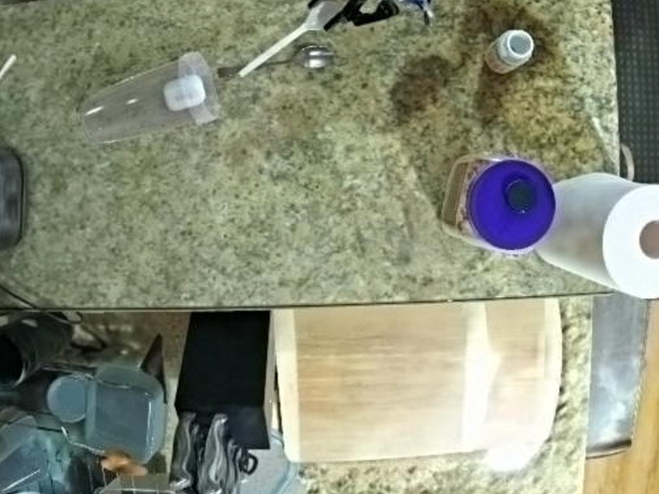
Planning a pinch grasp on the tall clear plastic container at (126, 118): how wide is it? Answer in inches.
Answer:
Approx. 3.5 inches.
Camera-to-tall clear plastic container at (126, 118) range? Answer in inches.
Answer:
Approx. 33.3 inches.
